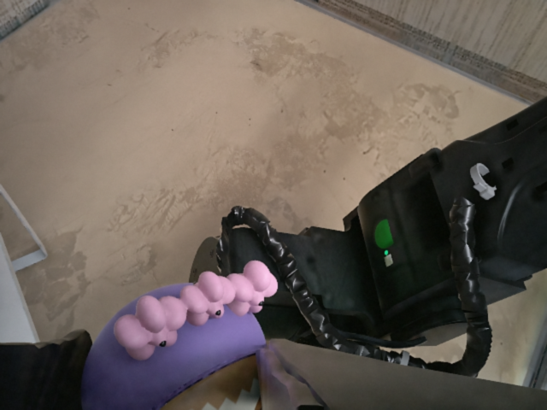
- From the camera, how far is point (219,76) (centimetres)? Round it. Leave out the unit.
= 63
- Determine whether point (470,286) is positioned at a distance of less than 30 centimetres from the camera. True or false?
= true
- point (90,277) further from lens than point (321,37)
True or false?
= false
- Which is at less depth: point (503,123) or point (197,42)?
= point (503,123)
- how far between point (321,37) and point (446,257)
(in centimetres) Round it. Leave out the unit.
= 52
- Judge whether point (446,257) lies more than 9.8 centimetres away from the camera. True or false?
= true
